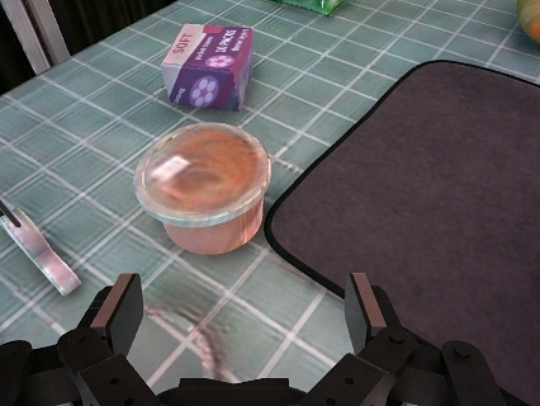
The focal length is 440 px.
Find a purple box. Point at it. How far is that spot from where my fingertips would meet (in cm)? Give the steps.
Where the fingertips would meet: pixel (244, 284), depth ~ 19.0 cm
Purple box: pixel (213, 83), depth ~ 37.6 cm
Ahead = object depth - fingertip depth = 37.6 - 19.0 = 18.6 cm
Right of the fingertips ~ -3.4 cm
Down from the fingertips ~ -13.7 cm
Total distance = sqrt(ahead**2 + right**2 + down**2) = sqrt(18.6**2 + (-3.4)**2 + (-13.7)**2) = 23.3 cm
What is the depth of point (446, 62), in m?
0.44
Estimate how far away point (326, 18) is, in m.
0.51
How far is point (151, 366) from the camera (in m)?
0.25
